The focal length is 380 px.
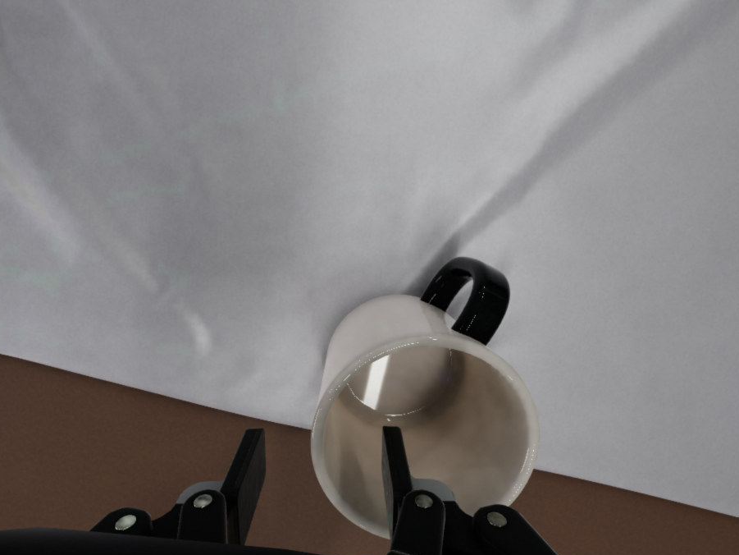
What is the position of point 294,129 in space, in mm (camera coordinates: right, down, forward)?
(-44, -85, 214)

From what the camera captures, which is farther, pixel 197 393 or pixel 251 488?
pixel 197 393

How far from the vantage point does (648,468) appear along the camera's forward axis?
0.271 m

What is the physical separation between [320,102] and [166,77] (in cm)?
8.6

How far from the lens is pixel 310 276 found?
0.230 m

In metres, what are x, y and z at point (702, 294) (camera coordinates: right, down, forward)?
(0.209, 0.011, 0.254)

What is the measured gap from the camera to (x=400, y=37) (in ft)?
0.690

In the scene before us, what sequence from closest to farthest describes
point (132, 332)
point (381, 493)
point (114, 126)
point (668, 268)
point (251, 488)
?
1. point (251, 488)
2. point (381, 493)
3. point (114, 126)
4. point (132, 332)
5. point (668, 268)

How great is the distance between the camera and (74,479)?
0.247 meters

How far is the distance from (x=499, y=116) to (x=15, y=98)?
0.888 feet

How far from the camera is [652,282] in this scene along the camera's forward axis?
0.250m

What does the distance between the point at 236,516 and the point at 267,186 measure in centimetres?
16.5

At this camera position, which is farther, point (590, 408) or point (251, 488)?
point (590, 408)

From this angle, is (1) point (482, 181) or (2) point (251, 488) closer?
(2) point (251, 488)

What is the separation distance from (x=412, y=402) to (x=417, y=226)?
11.1cm

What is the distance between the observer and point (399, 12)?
208 millimetres

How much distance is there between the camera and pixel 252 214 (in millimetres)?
221

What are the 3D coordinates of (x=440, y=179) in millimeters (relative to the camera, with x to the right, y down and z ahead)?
(41, -58, 227)

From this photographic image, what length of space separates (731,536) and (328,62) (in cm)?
43.1

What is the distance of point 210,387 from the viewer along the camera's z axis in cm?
23.5

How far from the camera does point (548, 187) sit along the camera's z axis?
23.3cm

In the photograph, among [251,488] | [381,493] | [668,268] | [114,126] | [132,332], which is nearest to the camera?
[251,488]

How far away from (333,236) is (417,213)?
0.052 metres
